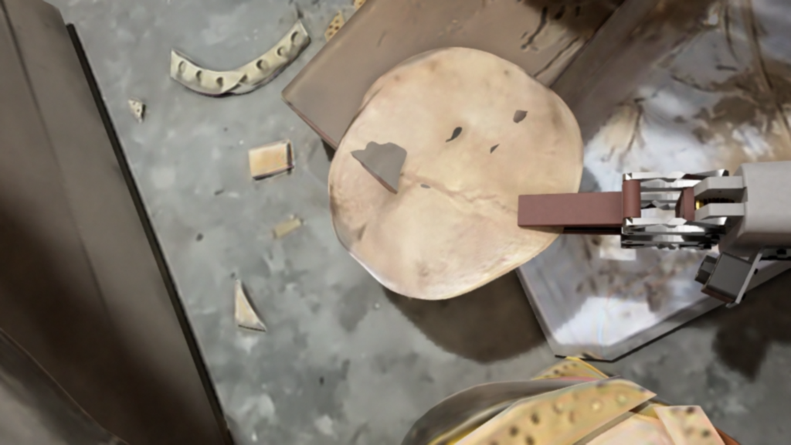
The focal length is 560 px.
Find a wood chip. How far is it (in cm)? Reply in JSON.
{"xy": [282, 149], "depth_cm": 52.3}
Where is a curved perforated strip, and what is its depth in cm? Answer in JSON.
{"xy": [233, 78], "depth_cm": 55.3}
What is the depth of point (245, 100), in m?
0.551
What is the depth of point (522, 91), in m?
0.395
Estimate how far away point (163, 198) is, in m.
0.545
